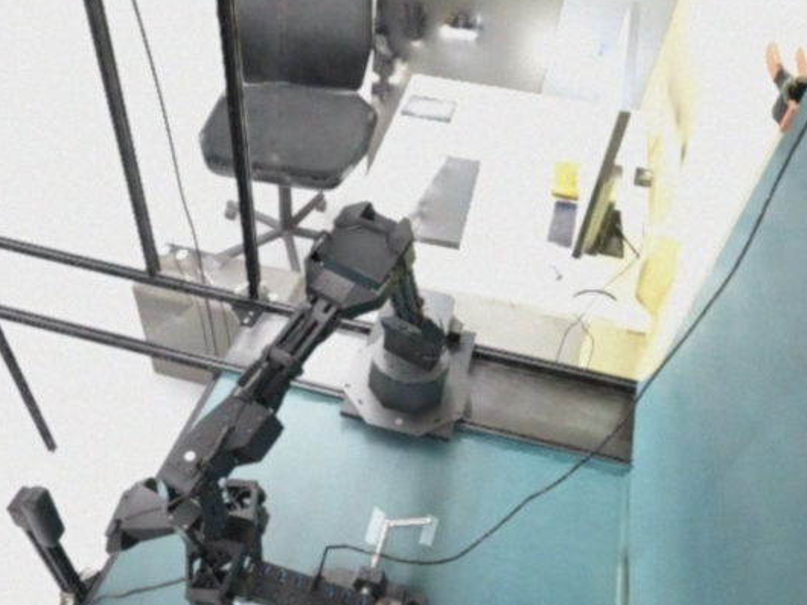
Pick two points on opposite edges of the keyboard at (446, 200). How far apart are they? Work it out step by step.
Real span ≈ 12.4 cm
Edge pixels: (417, 193), (470, 207)
Span in the image = √((470 - 417)² + (207 - 193)²) = 55 px
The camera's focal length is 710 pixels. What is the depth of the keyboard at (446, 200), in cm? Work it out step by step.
Depth = focal length · real span / span in the image = 710 · 12.4 / 55 = 160.1 cm
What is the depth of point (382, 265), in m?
0.78
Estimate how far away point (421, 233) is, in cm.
151.6
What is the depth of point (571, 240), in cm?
157.0
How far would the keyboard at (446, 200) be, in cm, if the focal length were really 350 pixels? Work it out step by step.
Depth = focal length · real span / span in the image = 350 · 12.4 / 55 = 78.9 cm
